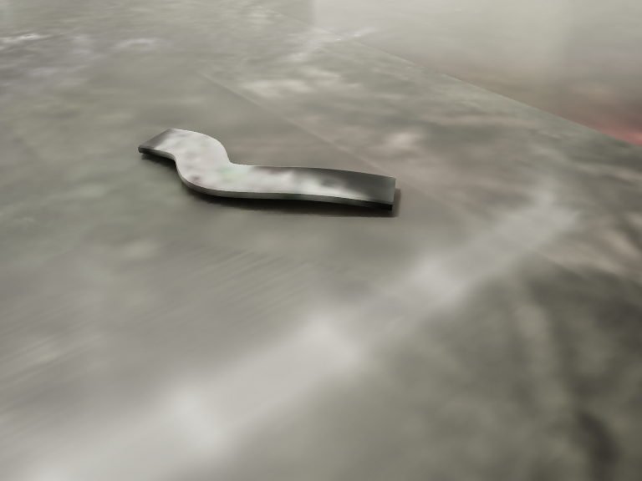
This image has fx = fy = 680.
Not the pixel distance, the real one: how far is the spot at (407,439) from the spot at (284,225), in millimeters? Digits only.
73

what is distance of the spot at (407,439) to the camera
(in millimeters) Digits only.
119

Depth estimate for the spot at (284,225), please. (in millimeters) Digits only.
175

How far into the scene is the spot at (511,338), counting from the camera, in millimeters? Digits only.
140

